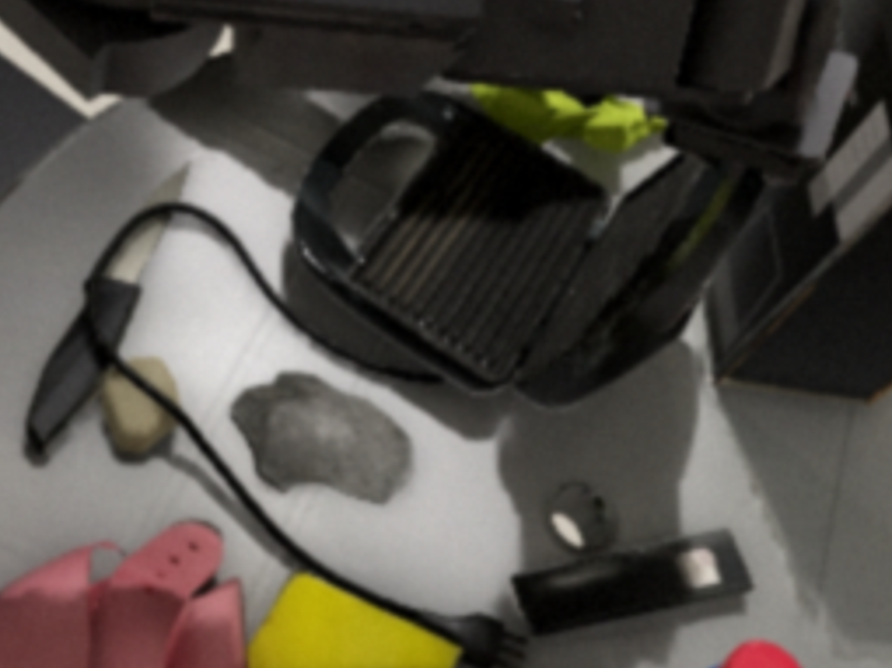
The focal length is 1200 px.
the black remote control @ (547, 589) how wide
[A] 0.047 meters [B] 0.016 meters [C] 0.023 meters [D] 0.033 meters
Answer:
A
